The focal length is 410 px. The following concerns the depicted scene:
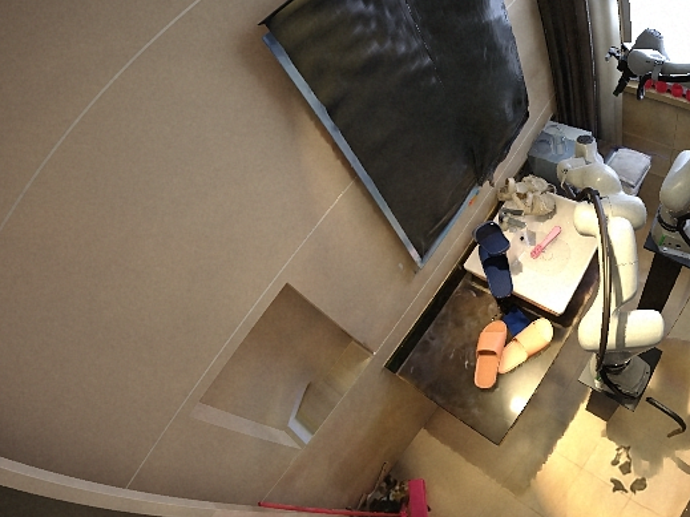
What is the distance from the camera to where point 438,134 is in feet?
3.847

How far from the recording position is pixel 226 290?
927 mm

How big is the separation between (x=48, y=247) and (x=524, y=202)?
1565 millimetres

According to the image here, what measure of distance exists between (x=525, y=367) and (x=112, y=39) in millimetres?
1522

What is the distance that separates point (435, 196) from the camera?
4.188 feet

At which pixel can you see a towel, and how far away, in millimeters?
(628, 165), 1427 millimeters

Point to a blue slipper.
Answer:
(501, 275)

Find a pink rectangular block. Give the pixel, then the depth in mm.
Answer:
[416, 511], 1679 mm

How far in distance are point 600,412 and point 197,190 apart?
72.88 inches

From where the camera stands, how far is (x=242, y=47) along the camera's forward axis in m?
0.729

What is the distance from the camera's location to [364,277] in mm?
1249

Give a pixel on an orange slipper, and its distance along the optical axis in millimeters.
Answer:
(488,364), 1386 millimeters

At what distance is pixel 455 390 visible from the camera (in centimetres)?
142.4

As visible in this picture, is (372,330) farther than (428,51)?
Yes

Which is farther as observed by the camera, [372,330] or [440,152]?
[372,330]

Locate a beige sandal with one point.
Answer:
(536,182)

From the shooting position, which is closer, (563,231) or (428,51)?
(428,51)

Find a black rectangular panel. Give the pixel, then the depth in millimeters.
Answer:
(419, 126), 1104 millimeters

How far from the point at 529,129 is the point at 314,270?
122.7 centimetres

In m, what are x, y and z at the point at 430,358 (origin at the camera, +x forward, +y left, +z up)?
(1.541, -0.333, -0.390)

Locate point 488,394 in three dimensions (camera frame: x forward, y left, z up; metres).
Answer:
(1.354, -0.518, -0.488)

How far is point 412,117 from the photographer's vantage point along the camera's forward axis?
42.15 inches

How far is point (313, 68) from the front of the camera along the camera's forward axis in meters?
0.811
